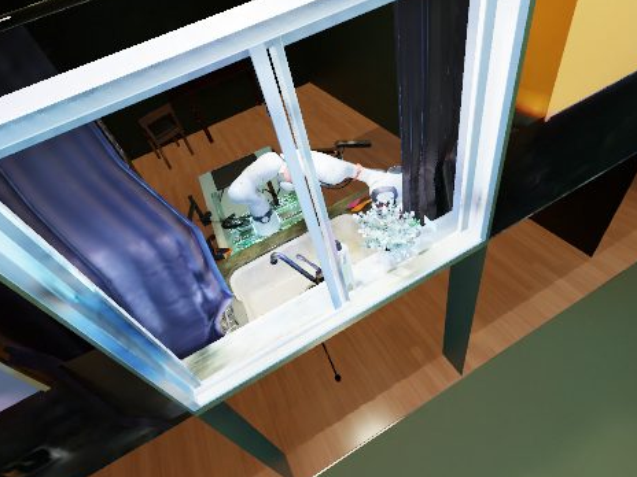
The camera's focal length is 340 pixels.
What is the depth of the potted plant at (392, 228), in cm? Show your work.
Physical size ≈ 19.4 cm
Opposite edges: (364, 248), (414, 213)
Size in pixels = √((414 − 364)² + (248 − 213)²) = 61 px
Depth = focal length × physical size ÷ size in pixels = 340 × 19.4 ÷ 61 = 108.1 cm
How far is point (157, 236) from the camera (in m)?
0.826
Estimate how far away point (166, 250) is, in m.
0.855
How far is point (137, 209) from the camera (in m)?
0.780
